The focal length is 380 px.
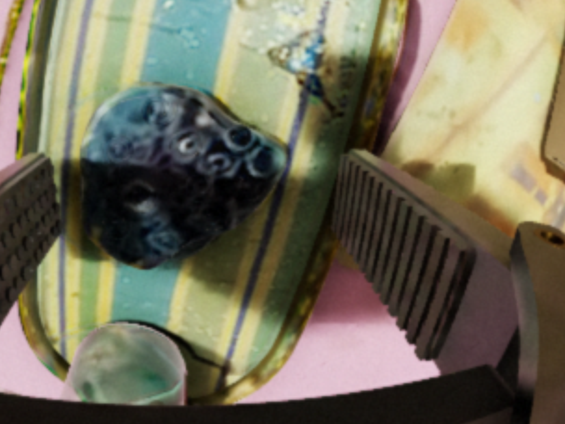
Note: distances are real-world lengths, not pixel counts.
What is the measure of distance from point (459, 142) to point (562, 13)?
88mm

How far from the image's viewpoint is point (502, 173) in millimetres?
148

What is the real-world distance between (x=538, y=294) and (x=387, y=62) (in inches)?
3.83

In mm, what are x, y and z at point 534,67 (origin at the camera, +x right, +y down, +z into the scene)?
(112, -61, 132)

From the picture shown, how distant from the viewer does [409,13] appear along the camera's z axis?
0.381ft

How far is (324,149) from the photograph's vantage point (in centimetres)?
12.4

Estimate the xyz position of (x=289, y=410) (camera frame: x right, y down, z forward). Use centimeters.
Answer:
(0.1, 1.4, 2.4)

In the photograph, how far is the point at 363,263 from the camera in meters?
0.085

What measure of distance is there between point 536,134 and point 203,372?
183mm

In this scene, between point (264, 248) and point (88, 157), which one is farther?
point (264, 248)

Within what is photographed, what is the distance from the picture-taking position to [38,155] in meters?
0.079

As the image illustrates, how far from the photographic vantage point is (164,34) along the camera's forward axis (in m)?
0.099

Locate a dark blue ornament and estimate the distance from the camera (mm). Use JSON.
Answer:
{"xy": [197, 162], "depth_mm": 101}

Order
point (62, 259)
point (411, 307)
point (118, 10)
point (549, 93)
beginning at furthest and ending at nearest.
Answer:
point (549, 93)
point (62, 259)
point (118, 10)
point (411, 307)

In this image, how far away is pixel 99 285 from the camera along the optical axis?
4.93 inches

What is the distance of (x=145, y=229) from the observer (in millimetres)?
105

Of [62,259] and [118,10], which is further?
[62,259]

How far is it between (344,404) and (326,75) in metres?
0.107
